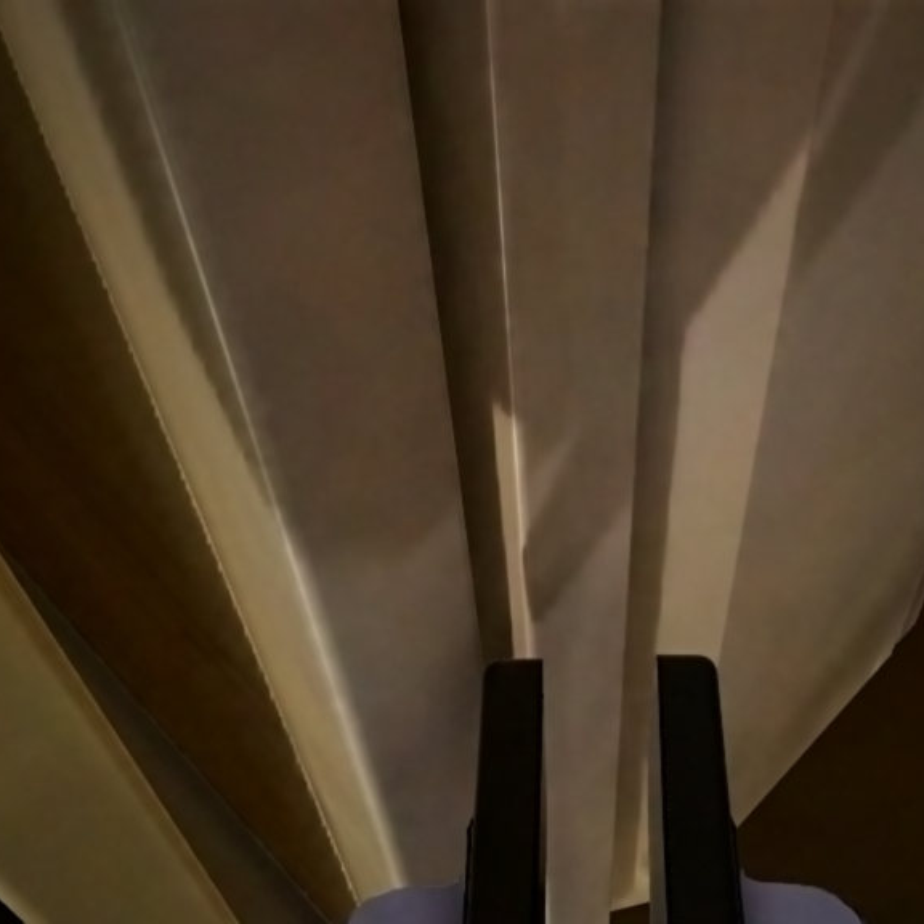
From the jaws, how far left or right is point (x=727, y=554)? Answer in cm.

Right 2.3 centimeters

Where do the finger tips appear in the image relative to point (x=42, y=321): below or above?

Below

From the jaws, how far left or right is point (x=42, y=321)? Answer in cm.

Left 6.4 centimeters

